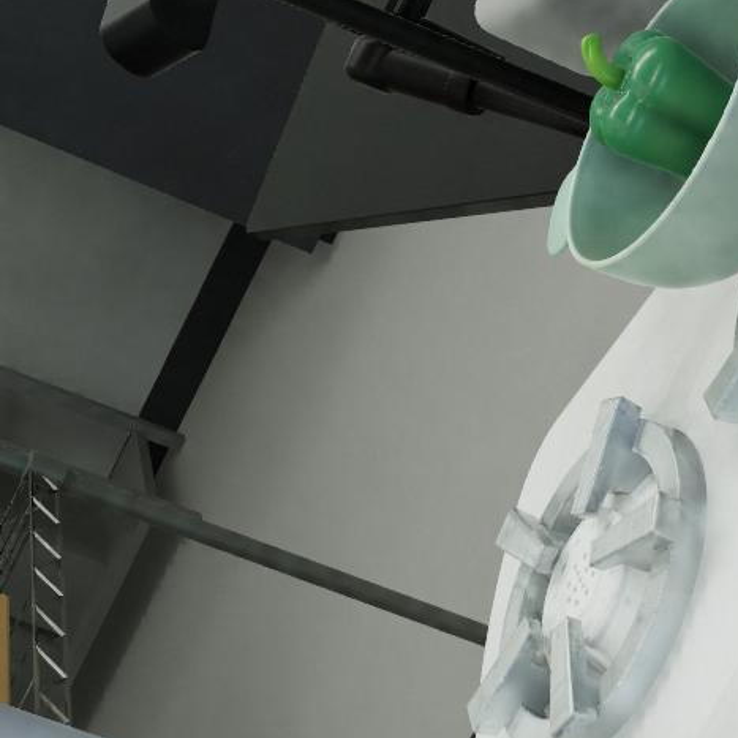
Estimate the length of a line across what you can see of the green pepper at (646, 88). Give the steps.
True size: about 4.5 cm
Edges: (614, 153), (672, 38)
Apparent size = sqrt((672 - 614)^2 + (153 - 38)^2) = 129 px
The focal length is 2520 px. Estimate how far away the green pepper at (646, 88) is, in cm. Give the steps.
Distance from the camera = focal length * true size / apparent size = 2520 * 4.5 / 129 = 87.9 cm
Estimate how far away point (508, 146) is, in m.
1.741
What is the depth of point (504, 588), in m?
1.035
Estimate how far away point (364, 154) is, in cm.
207.0
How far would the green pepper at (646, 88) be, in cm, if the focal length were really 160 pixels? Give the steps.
Distance from the camera = focal length * true size / apparent size = 160 * 4.5 / 129 = 5.6 cm
